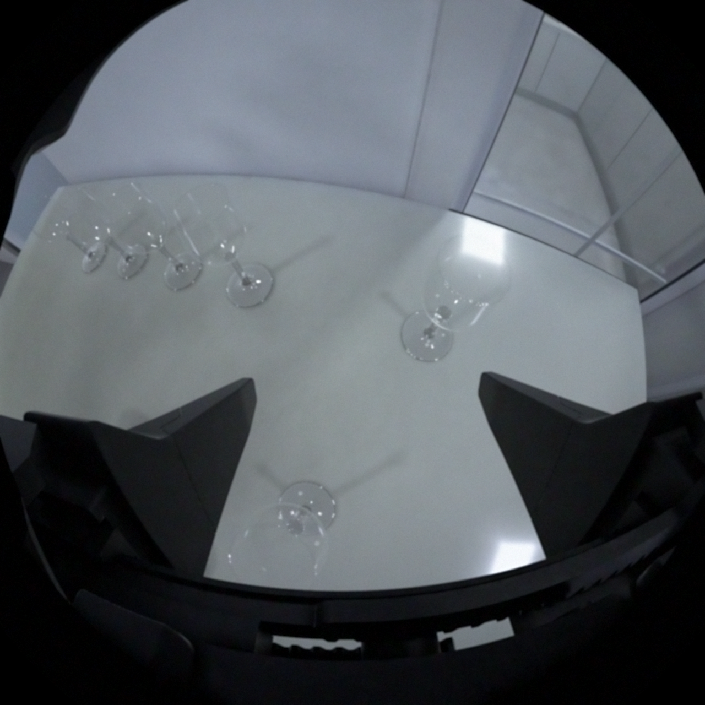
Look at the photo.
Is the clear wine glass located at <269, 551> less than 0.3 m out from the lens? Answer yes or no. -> Yes.
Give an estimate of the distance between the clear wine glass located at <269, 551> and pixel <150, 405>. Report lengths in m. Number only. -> 0.216
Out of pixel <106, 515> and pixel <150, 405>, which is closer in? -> pixel <106, 515>
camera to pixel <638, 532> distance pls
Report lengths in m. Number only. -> 0.026
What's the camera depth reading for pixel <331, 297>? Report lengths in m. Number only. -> 0.325
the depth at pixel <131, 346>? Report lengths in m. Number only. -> 0.312
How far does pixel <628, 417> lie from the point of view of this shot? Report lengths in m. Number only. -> 0.044
